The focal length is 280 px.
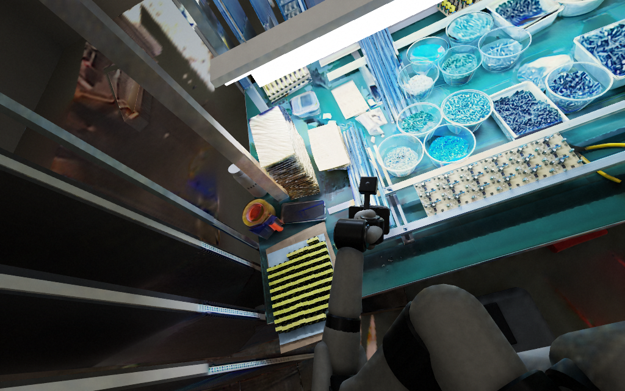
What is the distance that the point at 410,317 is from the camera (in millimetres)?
306

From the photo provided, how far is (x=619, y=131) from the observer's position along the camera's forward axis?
2.549ft

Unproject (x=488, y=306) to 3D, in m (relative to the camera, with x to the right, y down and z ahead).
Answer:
(0.710, 0.449, 1.110)

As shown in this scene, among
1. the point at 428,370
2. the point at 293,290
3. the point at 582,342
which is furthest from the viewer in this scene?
the point at 293,290

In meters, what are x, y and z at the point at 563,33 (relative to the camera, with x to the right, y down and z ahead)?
(0.886, -0.573, 0.974)

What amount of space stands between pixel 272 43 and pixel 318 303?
28.93 inches

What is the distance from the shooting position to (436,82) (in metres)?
1.073

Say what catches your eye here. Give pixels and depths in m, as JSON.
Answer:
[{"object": "beige circuit board panel", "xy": [541, 153], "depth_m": 0.760}, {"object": "metal rail", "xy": [486, 203], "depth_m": 0.764}, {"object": "blue tubes", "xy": [392, 62], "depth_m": 1.106}, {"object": "cup", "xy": [481, 25], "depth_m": 1.015}]

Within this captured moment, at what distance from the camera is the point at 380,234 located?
0.556m

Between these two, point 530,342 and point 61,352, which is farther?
point 530,342

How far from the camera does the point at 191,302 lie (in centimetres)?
70.1

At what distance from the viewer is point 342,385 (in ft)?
1.378

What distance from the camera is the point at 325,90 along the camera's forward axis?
4.179 ft

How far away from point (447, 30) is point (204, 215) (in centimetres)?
112.5

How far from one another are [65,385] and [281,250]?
0.637 metres

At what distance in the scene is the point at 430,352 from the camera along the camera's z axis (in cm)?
27.6

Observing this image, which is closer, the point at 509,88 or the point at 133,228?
the point at 133,228

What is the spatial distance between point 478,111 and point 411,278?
0.562 m
